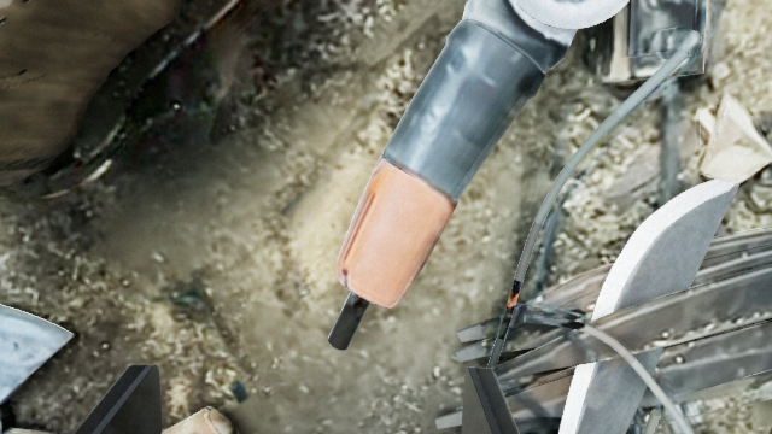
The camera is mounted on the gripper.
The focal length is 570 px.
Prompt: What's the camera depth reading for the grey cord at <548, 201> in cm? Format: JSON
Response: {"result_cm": 35.6}

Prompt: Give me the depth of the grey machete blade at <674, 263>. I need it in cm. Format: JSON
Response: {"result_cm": 39.7}

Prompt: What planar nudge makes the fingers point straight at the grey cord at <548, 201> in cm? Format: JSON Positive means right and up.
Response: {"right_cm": 12.6, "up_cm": 1.3}

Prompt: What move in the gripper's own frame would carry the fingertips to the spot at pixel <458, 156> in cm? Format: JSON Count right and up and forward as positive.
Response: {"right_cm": 6.7, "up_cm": 4.4, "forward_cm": 17.7}

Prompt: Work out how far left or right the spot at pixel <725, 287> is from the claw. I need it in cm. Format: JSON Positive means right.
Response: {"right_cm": 26.1}

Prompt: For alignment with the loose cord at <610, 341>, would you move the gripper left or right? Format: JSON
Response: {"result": "right"}

